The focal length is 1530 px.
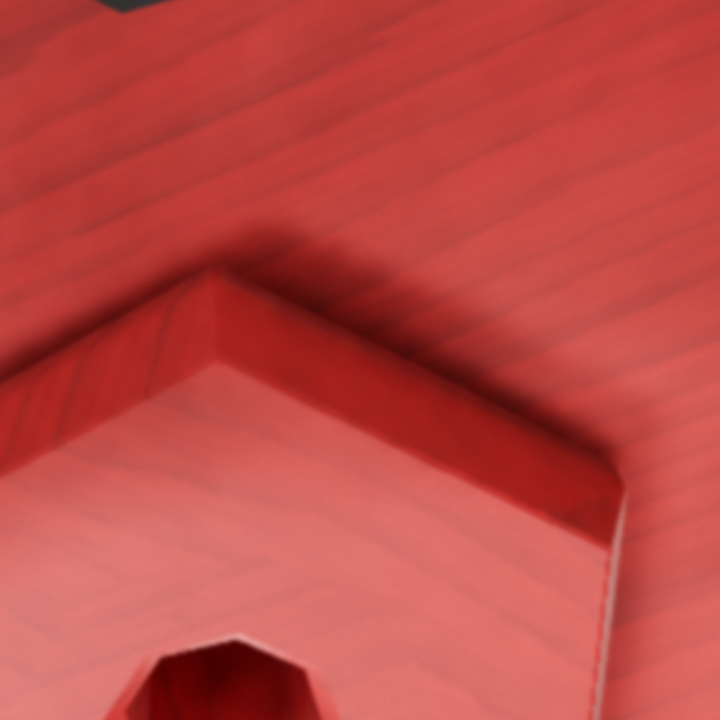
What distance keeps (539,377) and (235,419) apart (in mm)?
25

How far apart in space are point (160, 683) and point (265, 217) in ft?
0.149

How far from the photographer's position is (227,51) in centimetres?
10.3

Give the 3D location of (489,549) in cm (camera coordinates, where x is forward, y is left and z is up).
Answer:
(11.2, -0.9, -1.4)

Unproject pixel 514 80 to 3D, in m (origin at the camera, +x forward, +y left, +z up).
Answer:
(0.106, -0.010, 0.019)

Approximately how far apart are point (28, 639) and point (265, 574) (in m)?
0.018

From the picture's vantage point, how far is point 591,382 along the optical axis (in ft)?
0.384

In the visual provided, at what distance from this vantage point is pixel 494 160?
10.8 cm

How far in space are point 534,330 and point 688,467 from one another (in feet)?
0.058

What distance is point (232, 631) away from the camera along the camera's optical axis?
114mm

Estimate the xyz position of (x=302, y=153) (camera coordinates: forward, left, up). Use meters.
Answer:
(0.106, 0.004, 0.014)

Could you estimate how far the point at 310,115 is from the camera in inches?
4.14

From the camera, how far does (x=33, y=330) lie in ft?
0.363

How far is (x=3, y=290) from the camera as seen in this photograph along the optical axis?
0.358 ft

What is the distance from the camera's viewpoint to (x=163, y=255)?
109 mm

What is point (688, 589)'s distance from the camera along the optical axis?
0.416 ft
